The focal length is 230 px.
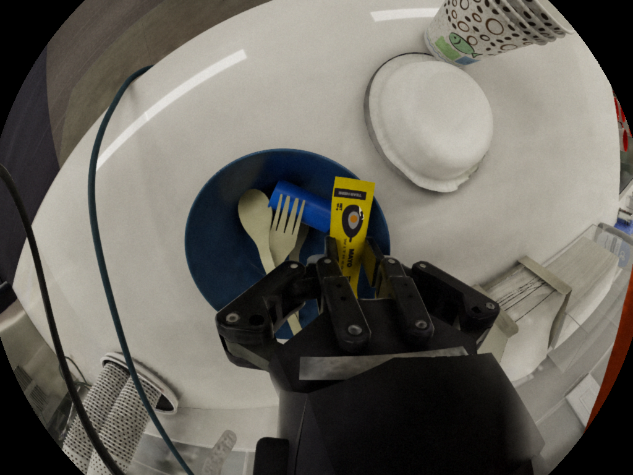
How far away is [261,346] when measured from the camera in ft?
0.262

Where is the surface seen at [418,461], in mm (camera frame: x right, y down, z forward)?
(16, 36, 21)

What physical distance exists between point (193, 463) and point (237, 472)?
125mm

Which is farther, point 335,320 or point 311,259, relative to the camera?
point 311,259

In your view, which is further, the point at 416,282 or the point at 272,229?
the point at 272,229

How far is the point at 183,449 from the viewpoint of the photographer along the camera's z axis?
303mm

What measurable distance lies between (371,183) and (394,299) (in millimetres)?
83

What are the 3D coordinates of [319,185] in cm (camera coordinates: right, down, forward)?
(0.3, -4.9, 20.9)

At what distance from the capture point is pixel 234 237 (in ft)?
0.767

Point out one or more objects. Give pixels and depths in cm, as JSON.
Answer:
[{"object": "blue cylinder", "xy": [321, 212], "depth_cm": 20.1}, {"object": "spoon", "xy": [253, 215], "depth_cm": 21.3}, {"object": "fork", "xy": [284, 240], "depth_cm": 20.1}]

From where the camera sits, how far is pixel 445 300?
107 mm

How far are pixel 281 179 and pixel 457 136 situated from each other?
0.164m

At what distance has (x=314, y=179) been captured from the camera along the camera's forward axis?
0.198 metres

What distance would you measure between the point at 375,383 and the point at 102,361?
0.652m

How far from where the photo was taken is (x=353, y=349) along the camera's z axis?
7.0 cm

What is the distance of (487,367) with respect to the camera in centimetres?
3.6

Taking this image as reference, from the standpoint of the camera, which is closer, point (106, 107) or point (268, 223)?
point (268, 223)

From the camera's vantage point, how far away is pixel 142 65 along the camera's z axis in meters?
0.766
